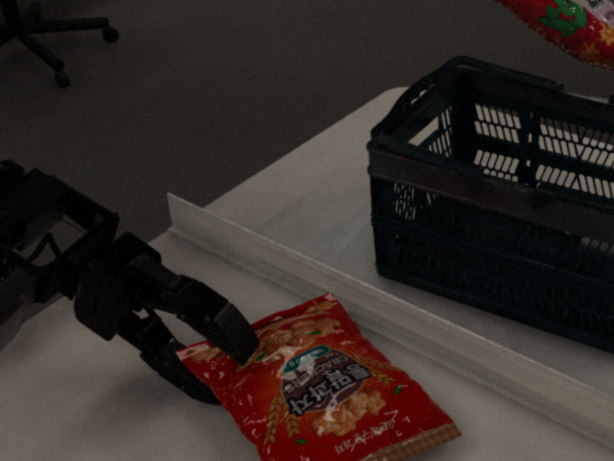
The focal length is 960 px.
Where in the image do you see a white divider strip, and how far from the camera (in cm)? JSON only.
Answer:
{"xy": [217, 237], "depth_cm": 107.4}

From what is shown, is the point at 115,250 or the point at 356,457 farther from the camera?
the point at 115,250

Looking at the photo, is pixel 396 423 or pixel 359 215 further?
pixel 359 215

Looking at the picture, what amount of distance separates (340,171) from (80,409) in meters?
0.46

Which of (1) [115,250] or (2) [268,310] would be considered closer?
(1) [115,250]

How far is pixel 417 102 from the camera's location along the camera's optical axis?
995mm

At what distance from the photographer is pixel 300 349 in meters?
0.85

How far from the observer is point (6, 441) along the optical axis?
0.87 metres

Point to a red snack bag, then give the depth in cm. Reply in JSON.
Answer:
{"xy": [572, 19], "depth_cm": 76.6}

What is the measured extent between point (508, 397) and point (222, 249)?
0.37 meters

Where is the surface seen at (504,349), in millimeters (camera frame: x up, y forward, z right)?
(-104, 841, 174)

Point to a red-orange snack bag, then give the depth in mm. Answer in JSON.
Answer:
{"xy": [309, 410], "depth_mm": 799}

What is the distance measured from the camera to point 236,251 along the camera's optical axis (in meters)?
1.06

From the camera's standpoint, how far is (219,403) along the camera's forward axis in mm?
872

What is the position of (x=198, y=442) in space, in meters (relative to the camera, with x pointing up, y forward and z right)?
(-0.183, 0.848, -0.093)

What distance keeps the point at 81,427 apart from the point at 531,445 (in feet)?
1.30

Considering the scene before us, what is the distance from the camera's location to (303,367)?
836 millimetres

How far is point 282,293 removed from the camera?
1007mm

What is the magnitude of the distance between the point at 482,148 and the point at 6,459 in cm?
59.2

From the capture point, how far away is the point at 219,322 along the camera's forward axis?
2.656ft
